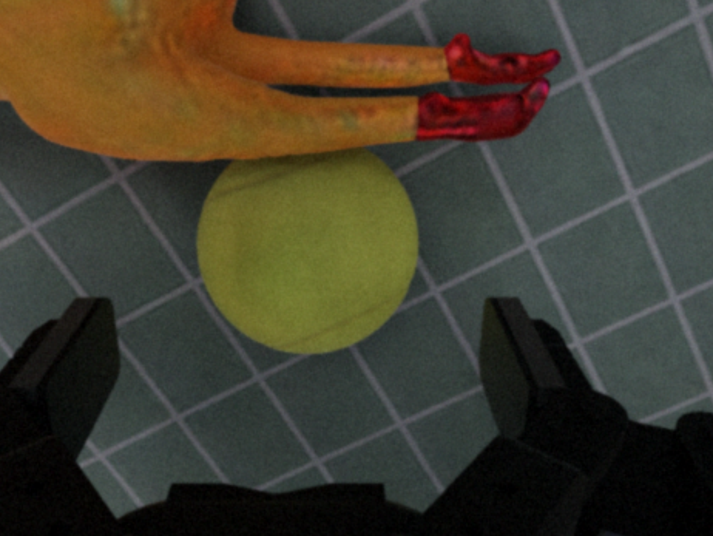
> What's the range from the camera to the spot at <42, 116>?
Its depth is about 0.155 m.
> What's the range from the camera to the orange rubber chicken located at <107, 39>?
Its depth is about 0.149 m.
> What's the range from the camera to the yellow tennis ball located at <295, 274>?
Its depth is about 0.173 m.
> What's the range from the camera to the spot at <610, 167>?
Its depth is about 0.233 m.
> What's the range from the camera to the spot at <355, 94>?
Its depth is about 0.219 m.
> What's the range from the camera to the spot at <16, 495>?
Its depth is about 0.087 m.
> Which is farther away in this picture, the spot at <244, 508> or the spot at <144, 485>?
The spot at <144, 485> is the farther one.
